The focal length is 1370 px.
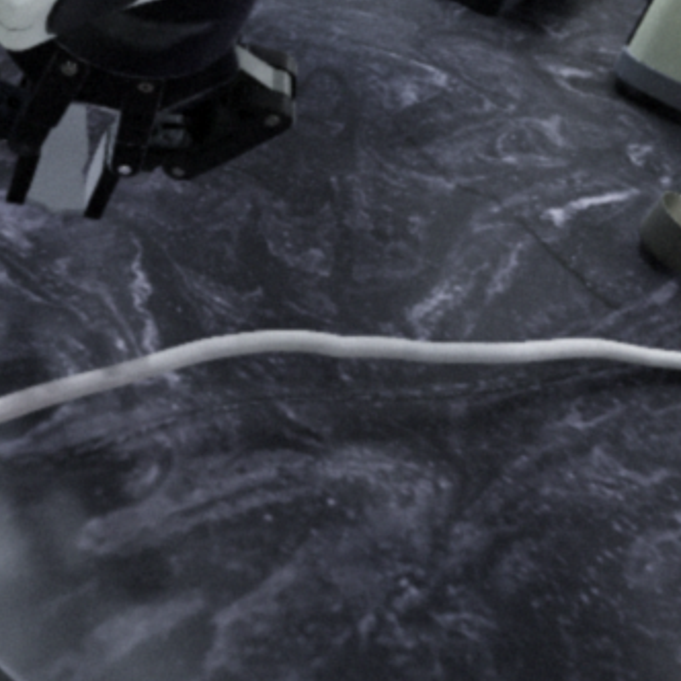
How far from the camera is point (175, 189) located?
26.23 inches

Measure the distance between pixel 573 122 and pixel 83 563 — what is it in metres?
0.546

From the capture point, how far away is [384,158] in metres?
0.768

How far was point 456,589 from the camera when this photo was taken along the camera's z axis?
1.689 ft

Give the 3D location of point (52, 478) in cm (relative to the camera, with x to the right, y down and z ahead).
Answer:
(-10.2, 4.8, 48.7)

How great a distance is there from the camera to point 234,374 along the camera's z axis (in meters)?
0.568

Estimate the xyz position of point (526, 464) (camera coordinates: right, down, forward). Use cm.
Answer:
(7.7, 5.1, 58.8)

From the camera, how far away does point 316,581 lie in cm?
49.3

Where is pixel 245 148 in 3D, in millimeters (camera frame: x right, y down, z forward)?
(-33, -67, 473)

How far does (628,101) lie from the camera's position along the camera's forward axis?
3.163ft

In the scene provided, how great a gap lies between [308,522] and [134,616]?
0.283 feet

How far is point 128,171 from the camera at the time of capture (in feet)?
1.595

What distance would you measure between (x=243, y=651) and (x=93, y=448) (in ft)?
0.320

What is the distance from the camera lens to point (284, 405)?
22.20 inches

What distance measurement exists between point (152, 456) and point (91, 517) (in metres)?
0.042

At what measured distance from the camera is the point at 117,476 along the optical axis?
0.499 metres
